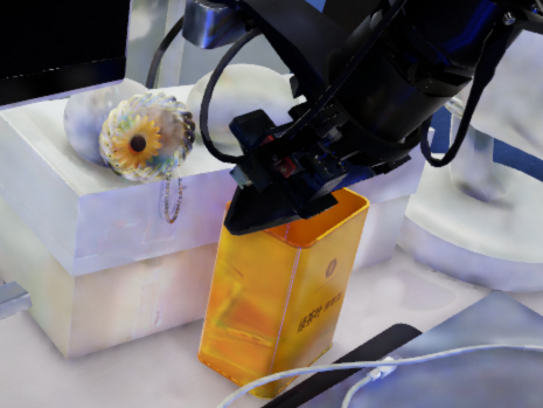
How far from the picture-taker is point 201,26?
455 millimetres

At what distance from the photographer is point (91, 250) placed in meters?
0.529

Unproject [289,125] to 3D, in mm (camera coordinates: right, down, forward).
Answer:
(9, -38, 445)

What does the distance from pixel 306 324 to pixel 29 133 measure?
203 mm

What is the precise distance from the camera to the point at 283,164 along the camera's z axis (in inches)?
16.74

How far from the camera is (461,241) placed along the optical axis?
71.7 centimetres

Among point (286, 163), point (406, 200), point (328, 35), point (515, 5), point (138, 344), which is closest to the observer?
point (515, 5)

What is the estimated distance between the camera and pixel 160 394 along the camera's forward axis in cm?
55.4

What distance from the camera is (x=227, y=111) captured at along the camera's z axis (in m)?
0.573

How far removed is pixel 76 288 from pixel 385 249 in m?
0.277

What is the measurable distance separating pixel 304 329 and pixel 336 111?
0.593ft

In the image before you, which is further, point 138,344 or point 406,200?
point 406,200

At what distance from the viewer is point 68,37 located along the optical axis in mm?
460

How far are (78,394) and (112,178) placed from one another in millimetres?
129

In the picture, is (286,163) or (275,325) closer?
(286,163)

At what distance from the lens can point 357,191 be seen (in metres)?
0.657

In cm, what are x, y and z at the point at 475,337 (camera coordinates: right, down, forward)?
(14.1, 9.2, 62.5)
